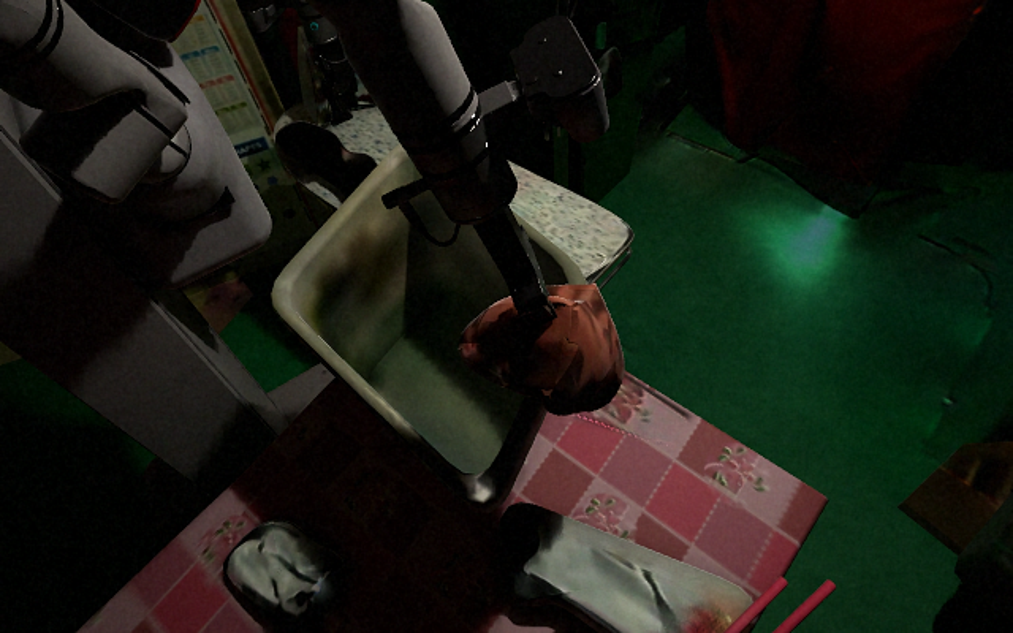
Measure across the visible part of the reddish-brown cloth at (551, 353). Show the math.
Actual span: about 14.3 cm
Edge pixels: (476, 373), (618, 336)
Span in pixels = sqrt((618 - 476)^2 + (373 - 336)^2) = 147 px
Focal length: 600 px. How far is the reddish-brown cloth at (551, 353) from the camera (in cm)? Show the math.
Depth = focal length * actual span / span in pixels = 600 * 14.3 / 147 = 58.4 cm
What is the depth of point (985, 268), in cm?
187.1
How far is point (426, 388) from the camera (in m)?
0.93
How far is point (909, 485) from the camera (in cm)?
150.2
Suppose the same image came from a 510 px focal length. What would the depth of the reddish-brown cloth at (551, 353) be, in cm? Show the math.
Depth = focal length * actual span / span in pixels = 510 * 14.3 / 147 = 49.6 cm
